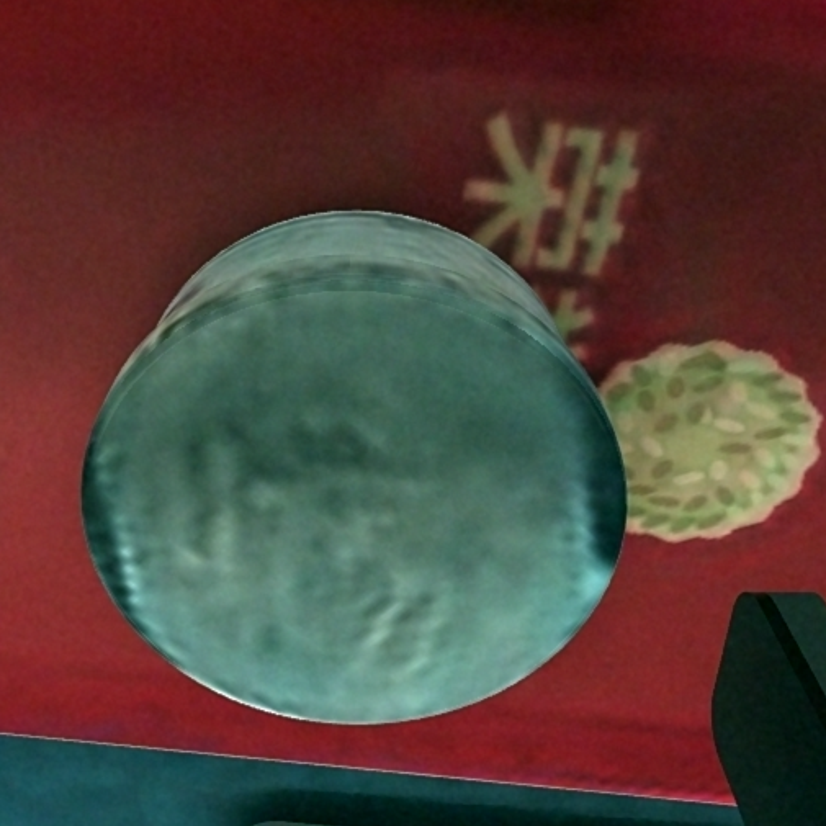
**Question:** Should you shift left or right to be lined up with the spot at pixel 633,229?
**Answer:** Right

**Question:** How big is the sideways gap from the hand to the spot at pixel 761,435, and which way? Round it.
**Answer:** Right by 0.06 m

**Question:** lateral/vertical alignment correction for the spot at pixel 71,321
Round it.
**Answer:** Left by 0.04 m, then up by 0.02 m

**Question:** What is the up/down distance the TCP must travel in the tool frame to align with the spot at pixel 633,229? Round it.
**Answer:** Up by 0.03 m

